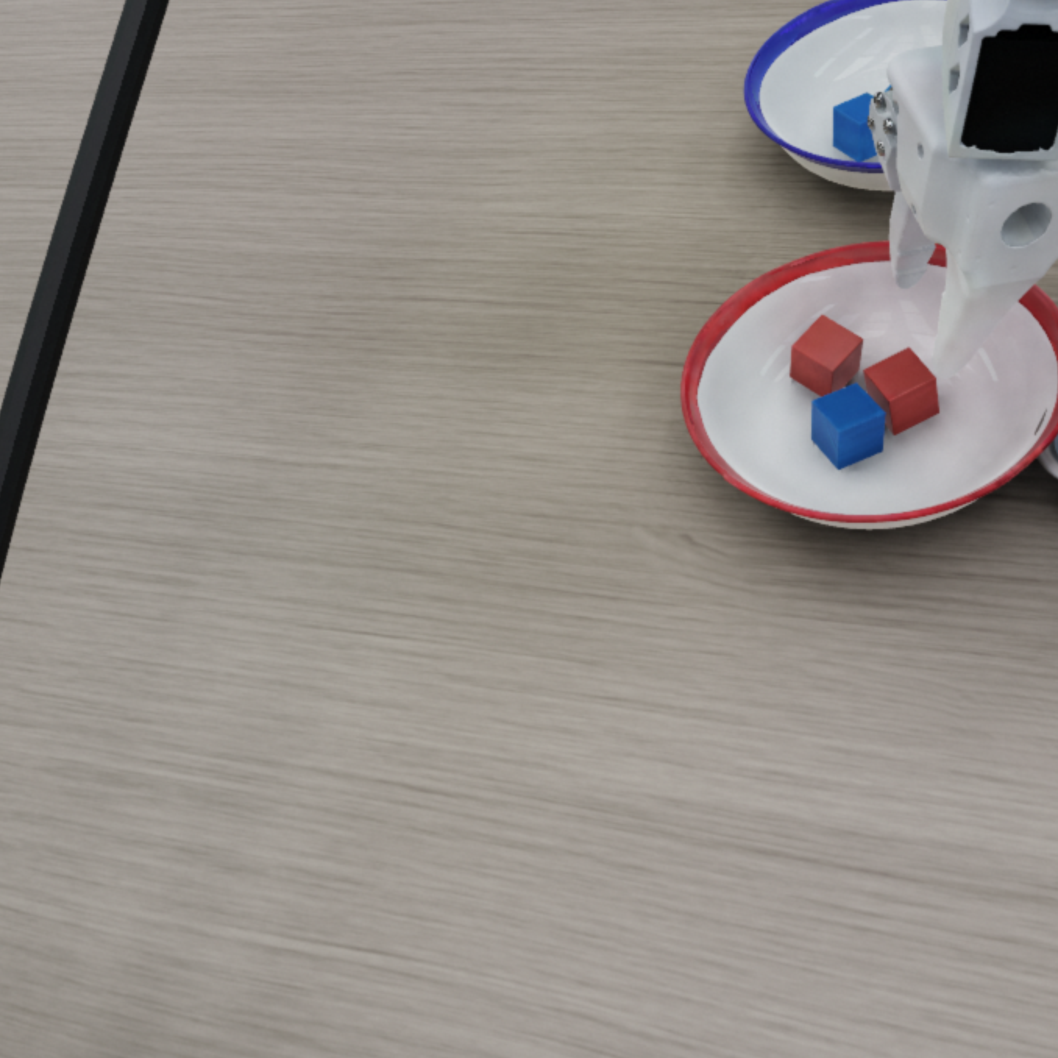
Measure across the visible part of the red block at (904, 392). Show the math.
Physical span ≈ 2.7 cm
Edge pixels: (887, 357), (920, 422)
Span in the image = √((920 - 887)² + (422 - 357)²) = 73 px
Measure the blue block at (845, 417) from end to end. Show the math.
Physical span ≈ 2.7 cm
Edge pixels: (834, 391), (863, 460)
Span in the image = √((863 - 834)² + (460 - 391)²) = 75 px
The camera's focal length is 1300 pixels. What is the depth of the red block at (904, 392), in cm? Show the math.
Distance = focal length × physical span / span in the image = 1300 × 2.7 / 73 = 48.1 cm
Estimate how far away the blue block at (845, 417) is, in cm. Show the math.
Distance = focal length × physical span / span in the image = 1300 × 2.7 / 75 = 46.8 cm
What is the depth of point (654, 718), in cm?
43.5
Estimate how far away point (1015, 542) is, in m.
0.45
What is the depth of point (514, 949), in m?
0.39
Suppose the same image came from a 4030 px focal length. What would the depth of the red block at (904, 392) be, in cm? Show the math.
Distance = focal length × physical span / span in the image = 4030 × 2.7 / 73 = 149.1 cm
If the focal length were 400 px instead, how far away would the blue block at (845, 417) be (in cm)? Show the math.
Distance = focal length × physical span / span in the image = 400 × 2.7 / 75 = 14.4 cm
